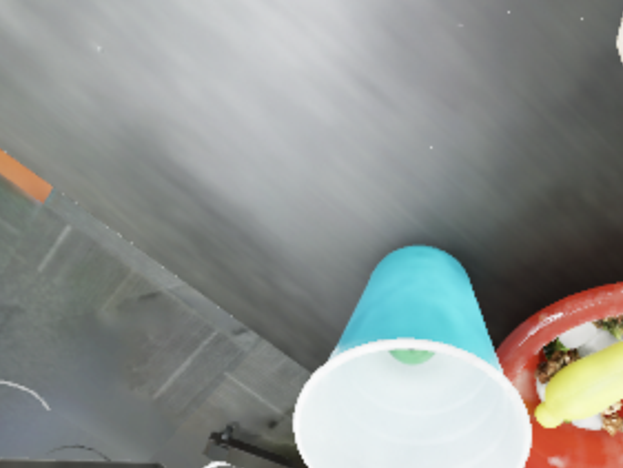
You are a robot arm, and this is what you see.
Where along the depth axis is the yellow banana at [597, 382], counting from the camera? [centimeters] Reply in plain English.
Seen from the camera, the yellow banana at [597, 382] lies at a depth of 24.7 centimeters.
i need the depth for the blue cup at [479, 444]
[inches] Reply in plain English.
From the lens, the blue cup at [479, 444] is about 8.5 inches away.
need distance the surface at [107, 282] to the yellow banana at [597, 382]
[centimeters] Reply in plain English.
Straight-line distance, the surface at [107, 282] to the yellow banana at [597, 382]: 127.2 centimeters.
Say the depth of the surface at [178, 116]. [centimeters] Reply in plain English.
From where the picture was taken, the surface at [178, 116] is about 28.9 centimeters away.
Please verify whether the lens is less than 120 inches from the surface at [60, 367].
yes
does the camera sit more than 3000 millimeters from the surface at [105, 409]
no
